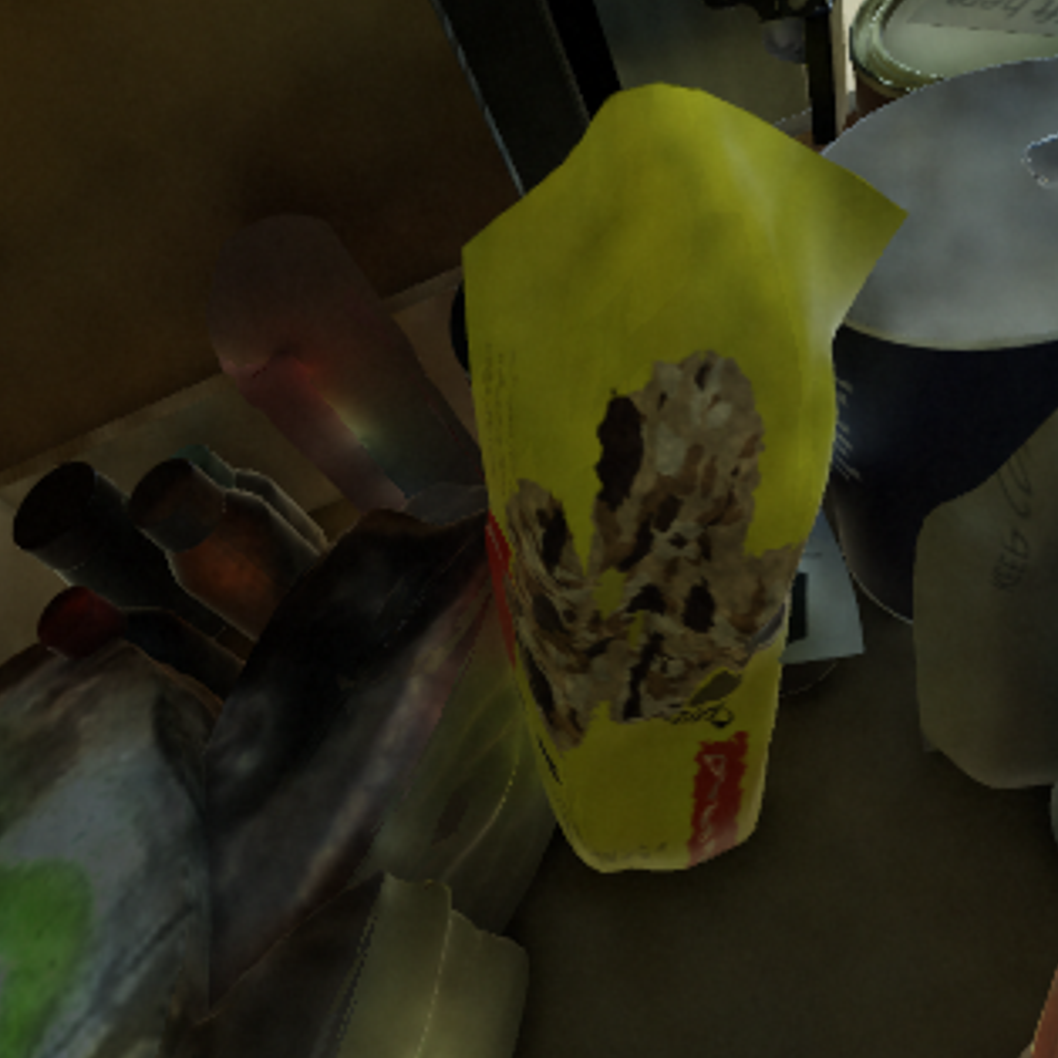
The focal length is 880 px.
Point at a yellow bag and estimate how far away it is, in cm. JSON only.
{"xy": [675, 308], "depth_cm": 14.2}
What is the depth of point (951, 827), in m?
0.244
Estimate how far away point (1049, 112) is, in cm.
18.8
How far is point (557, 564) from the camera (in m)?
0.172
